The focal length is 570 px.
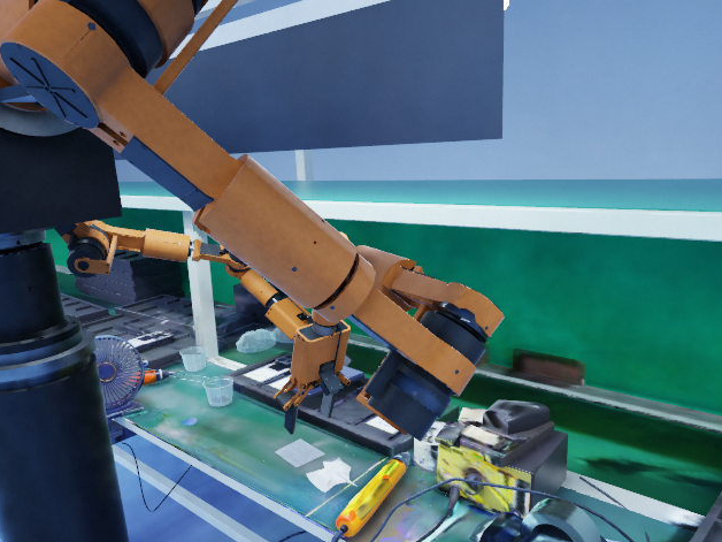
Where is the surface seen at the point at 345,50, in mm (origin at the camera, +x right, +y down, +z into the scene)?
(-19, -257, 679)

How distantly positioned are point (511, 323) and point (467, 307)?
0.817 m

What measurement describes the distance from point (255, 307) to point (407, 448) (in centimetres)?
83.8

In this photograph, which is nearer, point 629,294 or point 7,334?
point 7,334

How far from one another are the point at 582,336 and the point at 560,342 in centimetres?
4.8

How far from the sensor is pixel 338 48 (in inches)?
26.98

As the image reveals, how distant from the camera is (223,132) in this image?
852 mm

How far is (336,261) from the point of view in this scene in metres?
0.438

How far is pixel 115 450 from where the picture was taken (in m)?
1.993

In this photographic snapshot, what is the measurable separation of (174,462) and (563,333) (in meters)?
1.740

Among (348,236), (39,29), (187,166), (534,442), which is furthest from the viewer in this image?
(348,236)

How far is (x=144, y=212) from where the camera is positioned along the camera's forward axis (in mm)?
2198

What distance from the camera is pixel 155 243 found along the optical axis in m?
1.170

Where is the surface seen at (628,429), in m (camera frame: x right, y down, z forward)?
(0.474, 0.283, 1.034)

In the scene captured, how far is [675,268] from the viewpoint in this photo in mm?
1060

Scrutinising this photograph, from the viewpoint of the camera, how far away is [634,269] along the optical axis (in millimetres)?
1104

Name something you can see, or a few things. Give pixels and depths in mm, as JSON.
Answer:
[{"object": "dark cord", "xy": [339, 533], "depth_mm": 750}, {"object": "tray", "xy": [163, 306], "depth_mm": 1856}, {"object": "electric screwdriver", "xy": [366, 510], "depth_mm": 774}, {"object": "dark blue desk fan", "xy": [113, 373], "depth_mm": 1132}]

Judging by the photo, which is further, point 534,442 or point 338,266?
point 534,442
